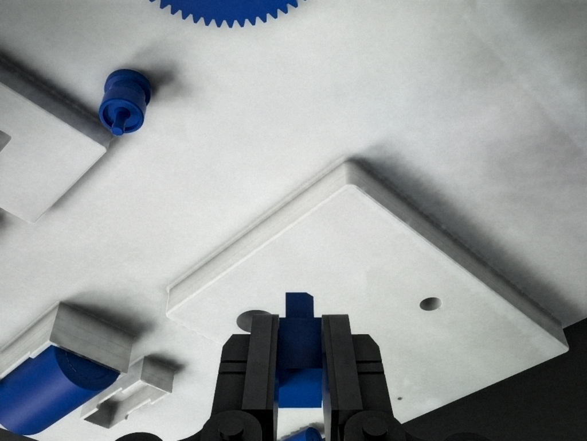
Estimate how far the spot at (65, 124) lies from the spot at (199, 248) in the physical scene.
Straight line: 0.077 meters.
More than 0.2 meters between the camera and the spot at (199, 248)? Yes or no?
yes
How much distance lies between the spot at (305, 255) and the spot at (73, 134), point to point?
The distance is about 0.093 meters.
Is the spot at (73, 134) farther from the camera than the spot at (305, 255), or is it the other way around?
That would be the spot at (305, 255).
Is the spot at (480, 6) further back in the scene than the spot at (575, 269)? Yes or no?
no
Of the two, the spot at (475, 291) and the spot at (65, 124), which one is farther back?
That would be the spot at (475, 291).
